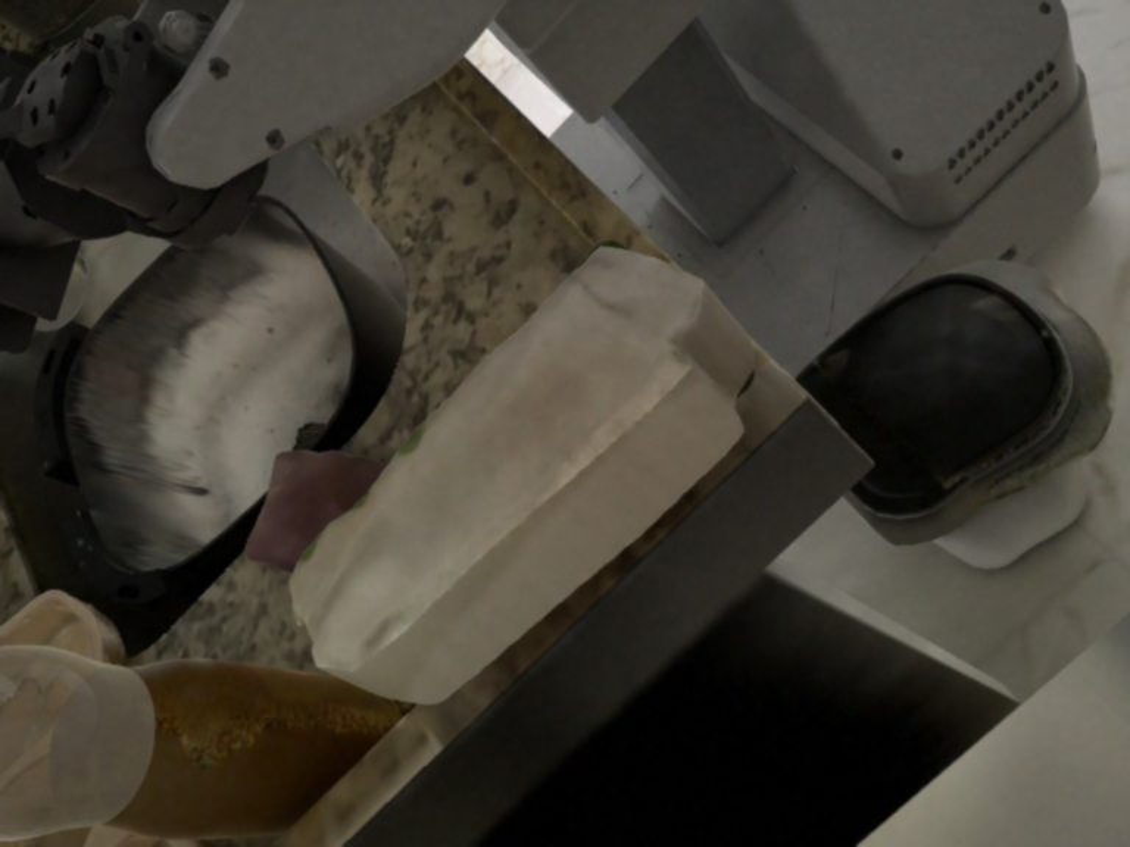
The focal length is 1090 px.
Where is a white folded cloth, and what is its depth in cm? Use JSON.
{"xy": [618, 344], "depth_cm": 34.9}
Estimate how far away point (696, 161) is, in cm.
110.9
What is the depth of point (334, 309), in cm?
83.7
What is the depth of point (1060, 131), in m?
1.083
